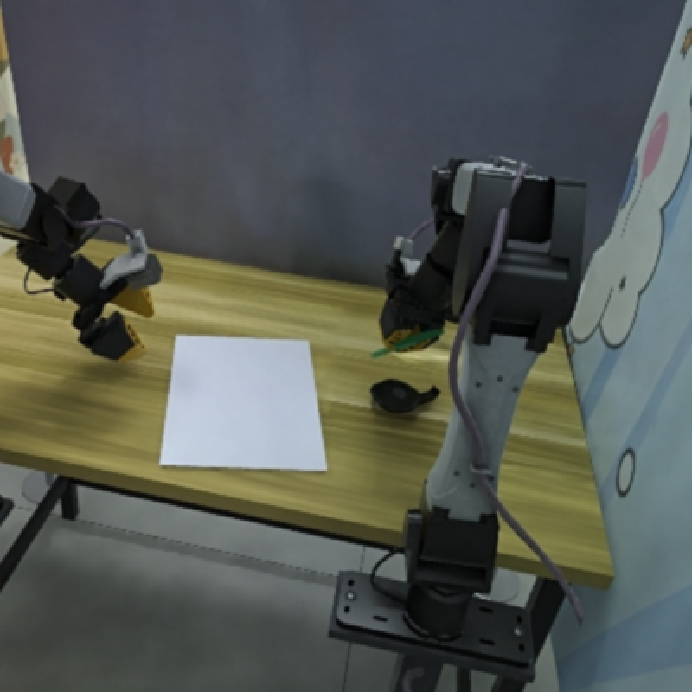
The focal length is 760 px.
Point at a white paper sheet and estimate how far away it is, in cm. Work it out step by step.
Position in the image: (265, 405)
Opposite edges: (168, 400), (318, 405)
Span in pixels = sqrt((318 - 168)^2 + (405 - 400)^2) = 150 px
Real span: about 21.3 cm
Depth = focal length * real span / span in pixels = 760 * 21.3 / 150 = 107.9 cm
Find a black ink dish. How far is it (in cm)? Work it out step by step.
Position in the image: (405, 397)
Opposite edges: (370, 392), (428, 403)
Span in pixels = sqrt((428 - 370)^2 + (403 - 392)^2) = 59 px
Real span: about 8.5 cm
Depth = focal length * real span / span in pixels = 760 * 8.5 / 59 = 109.5 cm
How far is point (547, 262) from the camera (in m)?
0.620
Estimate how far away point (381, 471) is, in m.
0.993
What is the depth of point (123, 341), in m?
0.986
